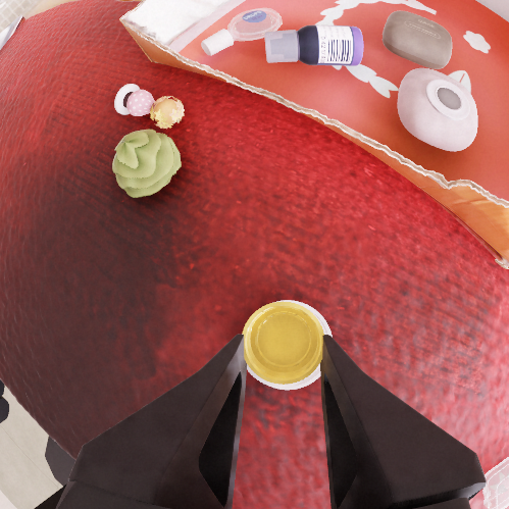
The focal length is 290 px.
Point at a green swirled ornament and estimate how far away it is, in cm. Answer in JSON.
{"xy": [140, 150], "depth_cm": 12.0}
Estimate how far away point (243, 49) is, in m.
0.153
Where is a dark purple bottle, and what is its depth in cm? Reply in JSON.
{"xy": [318, 48], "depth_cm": 12.8}
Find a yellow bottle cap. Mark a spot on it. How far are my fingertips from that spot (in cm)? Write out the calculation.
Where the fingertips would meet: at (283, 346), depth ≈ 11.3 cm
Yellow bottle cap: at (271, 348), depth ≈ 11.9 cm
Forward = object depth - fingertip depth = 11.9 - 11.3 = 0.6 cm
Right of the fingertips ≈ -0.5 cm
Down from the fingertips ≈ 0.2 cm
Total distance = √(forward² + right² + down²) = √(0.6² + (-0.5)² + 0.2²) = 0.8 cm
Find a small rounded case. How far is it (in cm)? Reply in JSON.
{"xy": [425, 51], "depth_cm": 13.0}
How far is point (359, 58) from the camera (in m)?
0.133
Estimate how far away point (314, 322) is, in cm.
11.1
